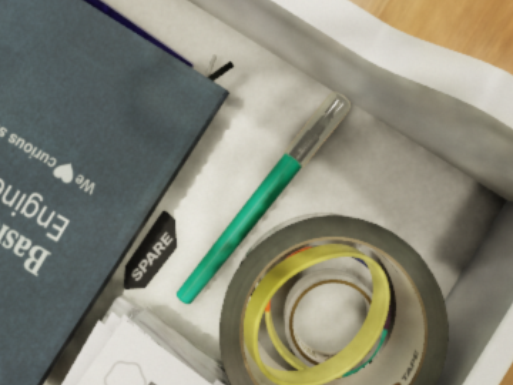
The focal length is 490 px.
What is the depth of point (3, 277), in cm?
23.0
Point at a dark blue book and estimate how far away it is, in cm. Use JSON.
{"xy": [73, 111], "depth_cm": 23.2}
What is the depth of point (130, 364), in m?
0.217
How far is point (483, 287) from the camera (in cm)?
22.7
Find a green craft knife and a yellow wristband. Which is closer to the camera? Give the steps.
Green craft knife: at (268, 191), depth ≈ 24.6 cm
Yellow wristband: at (277, 277), depth ≈ 20.3 cm
Depths: 20.3 < 24.6
Answer: yellow wristband
